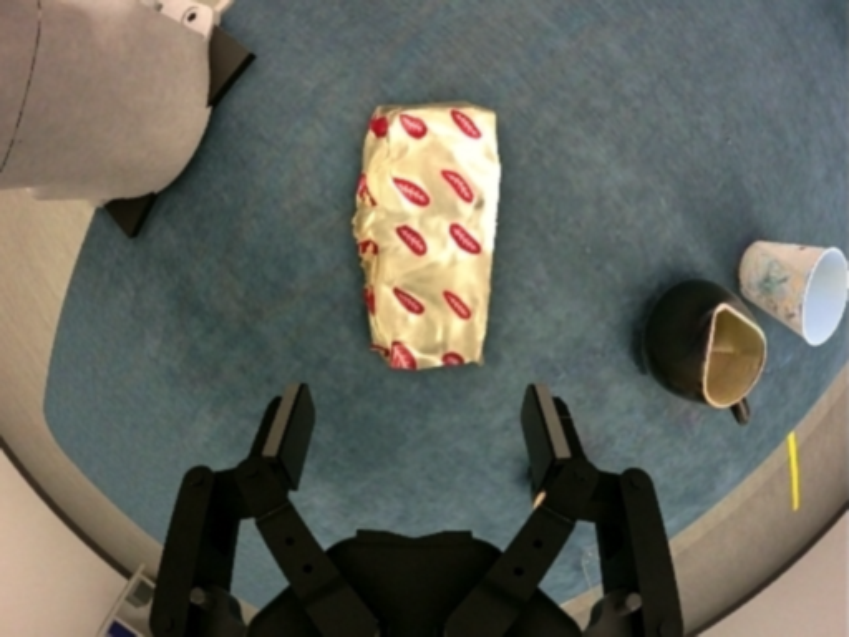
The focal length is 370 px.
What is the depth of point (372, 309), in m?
0.231
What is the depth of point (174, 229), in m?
0.233
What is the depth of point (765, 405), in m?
0.268
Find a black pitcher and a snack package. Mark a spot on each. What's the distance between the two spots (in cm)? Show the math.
Black pitcher: pixel (684, 325), depth ≈ 19.6 cm
Snack package: pixel (443, 291), depth ≈ 21.6 cm
Difference across the image ≈ 15.6 cm
Depth difference = 21.6 − 19.6 = 2.0 cm
Straight-line distance = √(difference across the image² + depth difference²) = √(15.6² + 2.0²) = 15.7 cm
